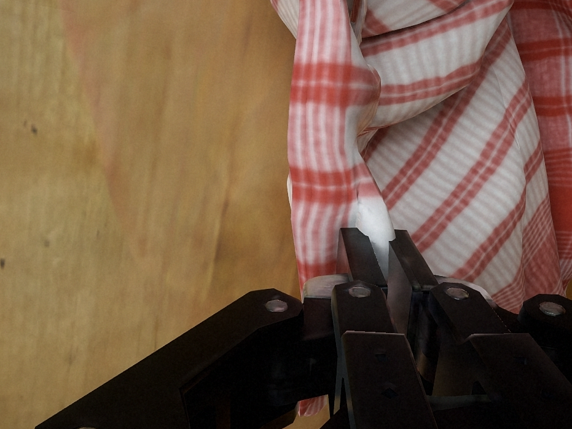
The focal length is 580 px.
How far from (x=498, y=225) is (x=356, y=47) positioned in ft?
0.468

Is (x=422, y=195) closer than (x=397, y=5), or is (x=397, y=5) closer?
(x=397, y=5)

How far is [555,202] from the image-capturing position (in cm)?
30.6

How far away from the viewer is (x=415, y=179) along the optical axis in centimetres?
28.4

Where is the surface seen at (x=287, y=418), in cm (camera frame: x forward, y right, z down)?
(12.2, 0.0, 4.3)

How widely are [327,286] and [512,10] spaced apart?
220 millimetres

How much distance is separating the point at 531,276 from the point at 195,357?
0.793 ft

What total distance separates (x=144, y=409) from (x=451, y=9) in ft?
0.607

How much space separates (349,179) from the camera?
161 mm

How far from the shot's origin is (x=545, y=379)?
9.1 centimetres

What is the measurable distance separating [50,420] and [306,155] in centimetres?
9.7

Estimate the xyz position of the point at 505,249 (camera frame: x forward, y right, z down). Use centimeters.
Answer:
(26.9, 10.3, 1.7)

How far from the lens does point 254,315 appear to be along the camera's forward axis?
11.3 cm

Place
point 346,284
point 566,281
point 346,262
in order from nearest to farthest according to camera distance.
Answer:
point 346,284, point 346,262, point 566,281

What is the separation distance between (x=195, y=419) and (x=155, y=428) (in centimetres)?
2.4

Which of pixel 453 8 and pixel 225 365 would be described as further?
pixel 453 8

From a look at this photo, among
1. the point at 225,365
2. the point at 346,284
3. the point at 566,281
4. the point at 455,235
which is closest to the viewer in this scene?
the point at 225,365

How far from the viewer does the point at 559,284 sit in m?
0.307

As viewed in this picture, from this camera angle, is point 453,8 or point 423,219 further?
point 423,219

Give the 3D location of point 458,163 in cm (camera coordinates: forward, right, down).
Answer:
(27.4, 8.2, -2.4)

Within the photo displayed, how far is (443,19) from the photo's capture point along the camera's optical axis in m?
0.217

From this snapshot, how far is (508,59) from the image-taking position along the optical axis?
0.274 metres

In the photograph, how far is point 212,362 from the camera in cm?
9.9
